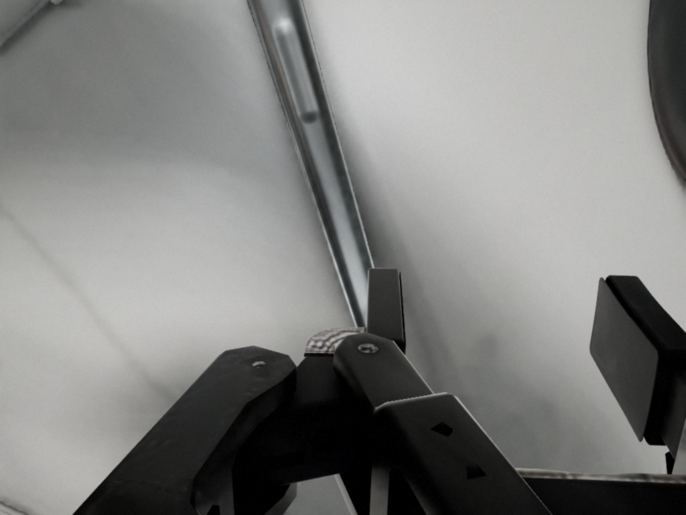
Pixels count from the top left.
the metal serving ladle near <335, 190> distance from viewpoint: 26.9 cm.
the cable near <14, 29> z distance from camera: 27.2 cm.
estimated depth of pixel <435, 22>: 28.8 cm.
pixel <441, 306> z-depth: 29.1 cm.
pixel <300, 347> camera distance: 28.7 cm.
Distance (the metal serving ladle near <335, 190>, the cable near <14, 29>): 14.2 cm.
